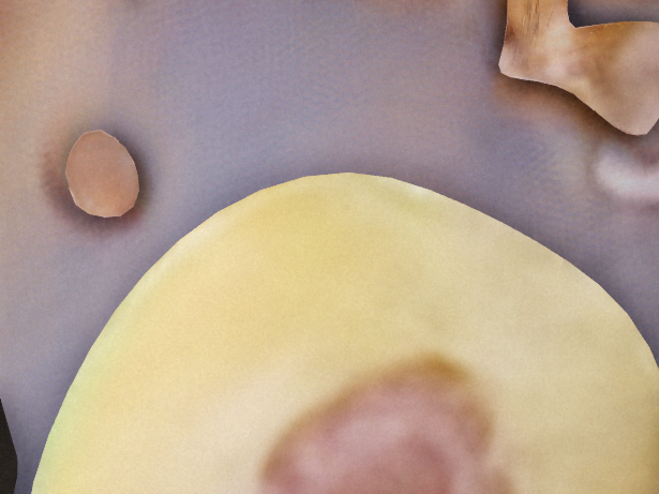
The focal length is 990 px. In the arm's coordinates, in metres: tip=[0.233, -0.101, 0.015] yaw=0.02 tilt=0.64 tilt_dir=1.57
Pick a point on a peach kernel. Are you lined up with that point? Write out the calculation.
Peach kernel: at (103, 184)
Spot straight below the gripper: (373, 393)
Offset right in the picture ≈ -0.034 m
Offset up in the picture ≈ 0.028 m
Picture right, in the arm's axes = (cos(yaw), sin(yaw)) = (cos(0.02), sin(0.02)) = (1.000, 0.020)
Picture up, in the arm's axes = (-sin(yaw), cos(yaw)) = (-0.020, 1.000)
Move = offset right · picture right + offset up · picture up = -0.034 · (1.000, 0.020) + 0.028 · (-0.020, 1.000) = (-0.035, 0.027) m
New position = tip + move = (0.233, -0.101) + (-0.035, 0.027) = (0.198, -0.074) m
Length of the move = √((-0.035)² + 0.027²) = 0.044 m
Lined up (within 0.02 m)? 0.044 ≥ 0.02, so no
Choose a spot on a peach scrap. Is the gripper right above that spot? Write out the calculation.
Peach scrap: at (613, 80)
Spot straight below the gripper: (373, 393)
Offset right in the picture ≈ 0.033 m
Offset up in the picture ≈ 0.040 m
Picture right, in the arm's axes = (cos(yaw), sin(yaw)) = (cos(0.02), sin(0.02)) = (1.000, 0.020)
Picture up, in the arm's axes = (-sin(yaw), cos(yaw)) = (-0.020, 1.000)
Move = offset right · picture right + offset up · picture up = 0.033 · (1.000, 0.020) + 0.040 · (-0.020, 1.000) = (0.032, 0.041) m
New position = tip + move = (0.233, -0.101) + (0.032, 0.041) = (0.265, -0.060) m
Length of the move = √(0.032² + 0.041²) = 0.052 m
Lined up (within 0.02 m)? 0.052 ≥ 0.02, so no
